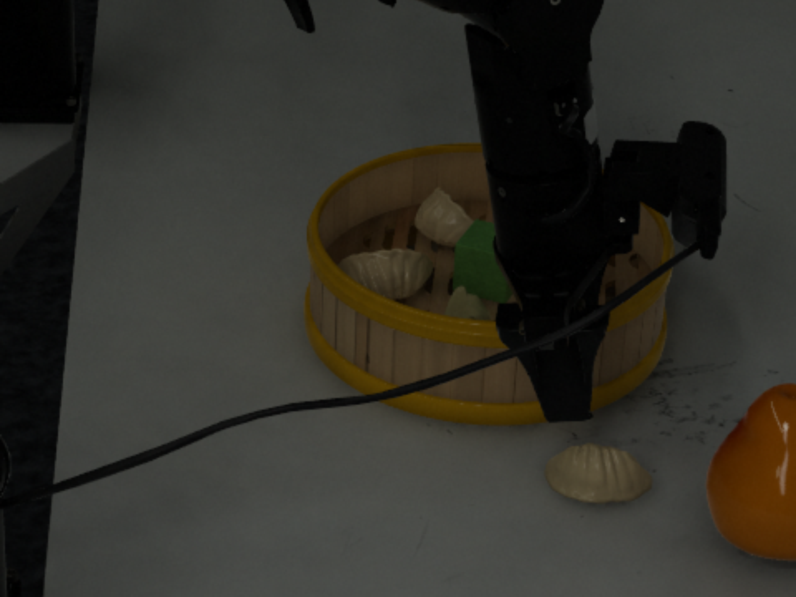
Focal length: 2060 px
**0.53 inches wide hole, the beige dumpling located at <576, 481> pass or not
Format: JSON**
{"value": false}

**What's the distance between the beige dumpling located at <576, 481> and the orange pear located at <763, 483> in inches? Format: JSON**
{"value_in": 4.5}

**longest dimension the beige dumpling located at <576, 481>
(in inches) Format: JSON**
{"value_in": 2.3}

